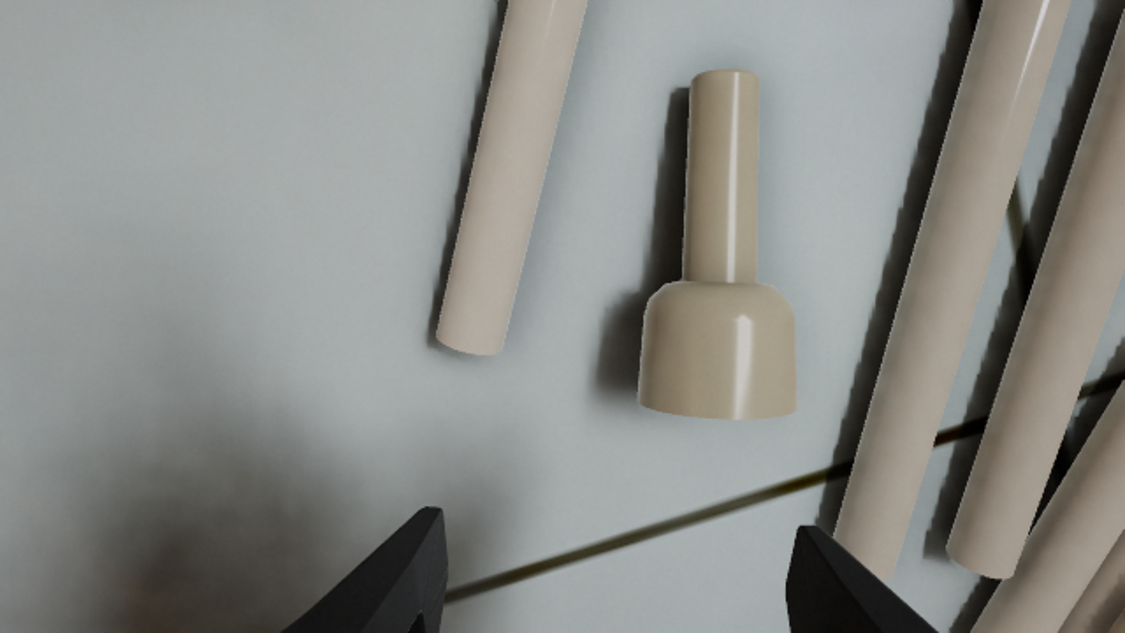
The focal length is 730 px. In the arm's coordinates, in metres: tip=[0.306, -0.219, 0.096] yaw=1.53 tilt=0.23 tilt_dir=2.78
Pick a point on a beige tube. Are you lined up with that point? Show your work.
Beige tube: pixel (1018, 51)
Going straight down, the gripper lands at: (584, 337)
Error right in the image ≈ 0.102 m
Error up in the image ≈ 0.079 m
Image right, in the arm's axes = (cos(yaw), sin(yaw)) = (cos(1.53), sin(1.53)) = (0.041, 0.999)
Image up, in the arm's axes = (-sin(yaw), cos(yaw)) = (-0.999, 0.041)
Move = error right * image right + error up * image up = 0.102 * (0.041, 0.999) + 0.079 * (-0.999, 0.041) = (-0.075, 0.105) m
Target = tip + move = (0.306, -0.219) + (-0.075, 0.105) = (0.231, -0.114) m
Length of the move = sqrt((-0.075)^2 + 0.105^2) = 0.129 m
Lined up (within 0.02 m)? 0.129 >= 0.02, so no
